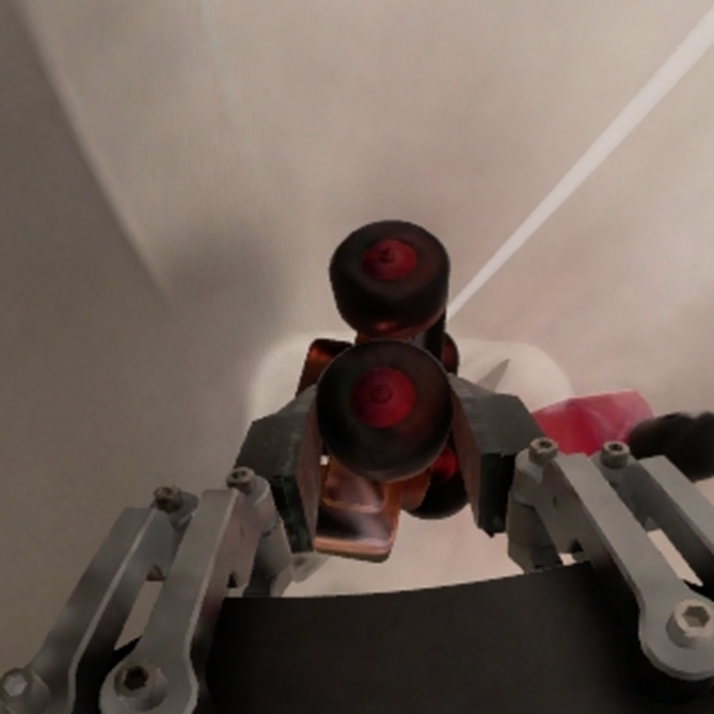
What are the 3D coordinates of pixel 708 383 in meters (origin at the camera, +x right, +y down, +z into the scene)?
(0.211, 0.016, 0.218)

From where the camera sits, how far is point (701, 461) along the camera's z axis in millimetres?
129

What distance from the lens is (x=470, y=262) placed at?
23.0 cm

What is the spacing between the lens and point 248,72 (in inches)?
4.68

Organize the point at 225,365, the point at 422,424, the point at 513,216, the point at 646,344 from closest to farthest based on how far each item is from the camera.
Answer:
1. the point at 422,424
2. the point at 513,216
3. the point at 225,365
4. the point at 646,344

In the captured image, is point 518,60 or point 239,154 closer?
point 518,60

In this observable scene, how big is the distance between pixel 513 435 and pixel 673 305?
8.98 inches

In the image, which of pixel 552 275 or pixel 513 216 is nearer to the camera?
pixel 513 216

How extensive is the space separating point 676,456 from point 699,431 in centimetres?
1.3

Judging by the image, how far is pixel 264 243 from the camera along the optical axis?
0.640 ft

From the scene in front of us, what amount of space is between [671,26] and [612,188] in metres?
0.09

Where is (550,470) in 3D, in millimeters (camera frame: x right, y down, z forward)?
(29, 17, 63)

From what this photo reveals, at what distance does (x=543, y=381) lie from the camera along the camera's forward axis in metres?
0.32

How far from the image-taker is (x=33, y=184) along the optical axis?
0.322 feet

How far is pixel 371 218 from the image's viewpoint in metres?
0.20

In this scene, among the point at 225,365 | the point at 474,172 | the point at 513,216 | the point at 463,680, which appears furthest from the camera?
the point at 225,365

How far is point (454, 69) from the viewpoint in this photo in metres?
0.13

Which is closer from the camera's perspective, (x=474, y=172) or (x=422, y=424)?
(x=422, y=424)

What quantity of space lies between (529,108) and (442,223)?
7.1 cm

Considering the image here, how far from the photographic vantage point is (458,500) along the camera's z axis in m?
0.16

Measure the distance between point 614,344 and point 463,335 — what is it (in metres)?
0.11

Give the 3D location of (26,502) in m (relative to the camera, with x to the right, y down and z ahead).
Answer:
(-0.088, 0.038, 0.095)

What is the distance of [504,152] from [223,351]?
0.16 metres
